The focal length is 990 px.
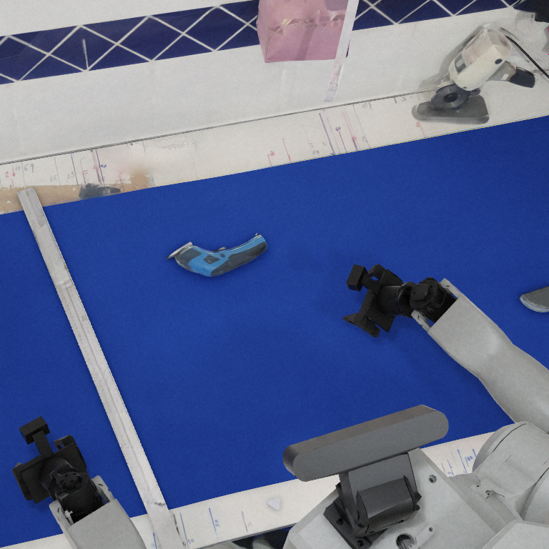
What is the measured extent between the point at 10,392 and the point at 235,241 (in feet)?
1.847

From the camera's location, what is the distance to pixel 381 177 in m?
2.248

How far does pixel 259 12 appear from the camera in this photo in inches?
75.86

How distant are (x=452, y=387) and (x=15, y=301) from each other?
2.987 feet

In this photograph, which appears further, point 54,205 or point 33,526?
point 54,205

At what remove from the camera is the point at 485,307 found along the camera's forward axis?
6.927 ft

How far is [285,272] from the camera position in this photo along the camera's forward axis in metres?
2.112

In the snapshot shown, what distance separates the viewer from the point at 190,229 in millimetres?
2144

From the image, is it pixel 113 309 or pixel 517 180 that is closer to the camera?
pixel 113 309

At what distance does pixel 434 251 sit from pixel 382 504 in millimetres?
1200

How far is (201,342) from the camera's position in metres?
2.021

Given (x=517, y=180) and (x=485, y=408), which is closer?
(x=485, y=408)

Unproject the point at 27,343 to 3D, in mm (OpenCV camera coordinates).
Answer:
(-495, 138, 1989)

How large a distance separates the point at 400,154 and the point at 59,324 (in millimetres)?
863

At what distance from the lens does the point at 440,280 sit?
2133 mm

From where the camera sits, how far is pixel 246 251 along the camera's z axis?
82.35 inches

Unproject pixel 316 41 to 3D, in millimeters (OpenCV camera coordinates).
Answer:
(81, -450, 1911)
